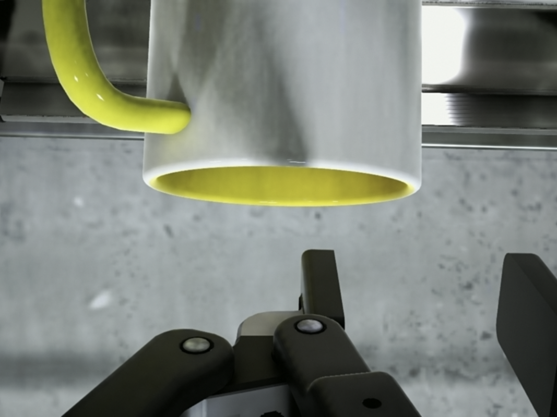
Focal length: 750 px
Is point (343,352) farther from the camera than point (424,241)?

No

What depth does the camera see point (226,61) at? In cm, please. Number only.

19.0

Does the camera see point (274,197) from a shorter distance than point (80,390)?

Yes

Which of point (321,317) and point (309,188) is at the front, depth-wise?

point (321,317)

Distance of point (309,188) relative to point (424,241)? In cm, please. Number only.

17.7

